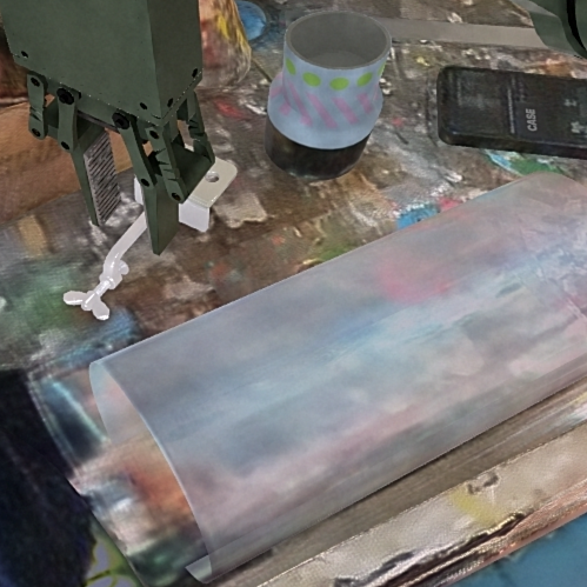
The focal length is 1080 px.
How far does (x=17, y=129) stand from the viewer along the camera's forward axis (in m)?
0.65

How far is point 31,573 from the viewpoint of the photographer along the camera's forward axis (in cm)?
53.1

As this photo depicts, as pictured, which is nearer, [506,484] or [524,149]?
[506,484]

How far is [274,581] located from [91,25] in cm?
27.6

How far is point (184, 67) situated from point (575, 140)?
1.205 feet

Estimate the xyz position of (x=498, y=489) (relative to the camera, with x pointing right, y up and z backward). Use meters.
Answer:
(0.106, -0.102, -0.562)

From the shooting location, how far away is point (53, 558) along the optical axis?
21.26 inches

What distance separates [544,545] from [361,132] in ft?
0.97

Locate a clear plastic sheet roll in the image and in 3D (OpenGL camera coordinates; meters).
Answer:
[367, 320], at (0.039, -0.014, -0.567)

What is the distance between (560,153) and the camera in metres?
0.79

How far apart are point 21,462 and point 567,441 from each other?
29.2 cm

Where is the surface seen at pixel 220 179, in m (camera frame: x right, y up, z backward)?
(-0.048, 0.075, -0.710)

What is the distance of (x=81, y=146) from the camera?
23.91 inches

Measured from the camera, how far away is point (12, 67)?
0.72 metres

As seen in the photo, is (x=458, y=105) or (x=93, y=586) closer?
(x=93, y=586)

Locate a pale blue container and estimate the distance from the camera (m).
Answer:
(326, 144), 0.721 m

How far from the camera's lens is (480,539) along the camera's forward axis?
0.54m

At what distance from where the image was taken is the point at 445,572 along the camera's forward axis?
0.55 meters

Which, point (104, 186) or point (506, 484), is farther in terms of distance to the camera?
point (104, 186)
